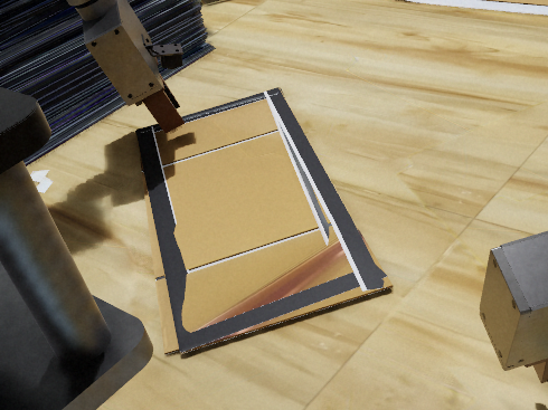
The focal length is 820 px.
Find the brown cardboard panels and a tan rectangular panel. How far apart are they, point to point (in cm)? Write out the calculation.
Brown cardboard panels: pixel (163, 313), depth ≈ 75.6 cm
Tan rectangular panel: pixel (236, 169), depth ≈ 92.6 cm
Gap in the image plane ≈ 15.9 cm
Depth gap = 92.6 − 75.6 = 17.0 cm
Distance = √(gap in the image plane² + depth gap²) = √(15.9² + 17.0²) = 23.3 cm
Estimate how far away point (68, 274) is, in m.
0.265
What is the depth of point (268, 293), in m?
0.748
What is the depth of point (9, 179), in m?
0.238
